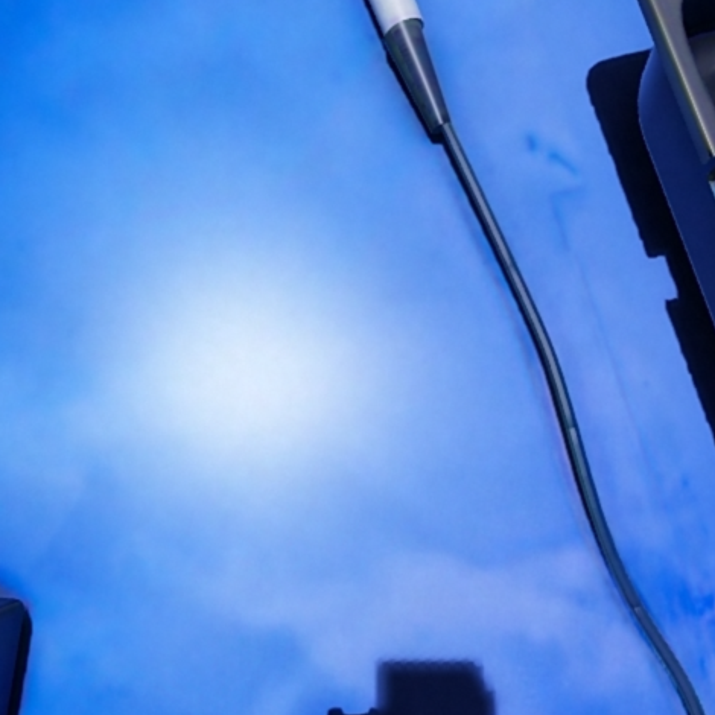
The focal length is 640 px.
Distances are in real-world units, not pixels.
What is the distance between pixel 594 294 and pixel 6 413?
0.17 metres

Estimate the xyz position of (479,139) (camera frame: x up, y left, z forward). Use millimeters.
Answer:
(66, -37, 199)

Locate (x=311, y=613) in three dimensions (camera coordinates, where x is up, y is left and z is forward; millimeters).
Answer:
(-69, 13, 169)

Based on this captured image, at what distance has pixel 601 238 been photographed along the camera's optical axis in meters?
0.19

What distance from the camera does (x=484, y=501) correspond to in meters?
0.18

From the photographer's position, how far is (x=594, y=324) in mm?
189

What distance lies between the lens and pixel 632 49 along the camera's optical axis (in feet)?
0.68

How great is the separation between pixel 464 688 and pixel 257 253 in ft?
0.43

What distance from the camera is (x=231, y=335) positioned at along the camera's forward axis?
18.3 centimetres

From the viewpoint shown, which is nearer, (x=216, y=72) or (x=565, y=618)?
(x=565, y=618)

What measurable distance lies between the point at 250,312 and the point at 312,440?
0.04m

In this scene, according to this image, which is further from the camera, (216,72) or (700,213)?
(216,72)

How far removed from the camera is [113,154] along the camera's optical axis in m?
0.19

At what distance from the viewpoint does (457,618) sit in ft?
0.56

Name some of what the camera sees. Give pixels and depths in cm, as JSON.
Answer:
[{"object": "dark grey cable", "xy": [610, 557], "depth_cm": 17.2}]

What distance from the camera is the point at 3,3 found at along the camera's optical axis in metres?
0.20

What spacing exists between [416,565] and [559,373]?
2.55 inches
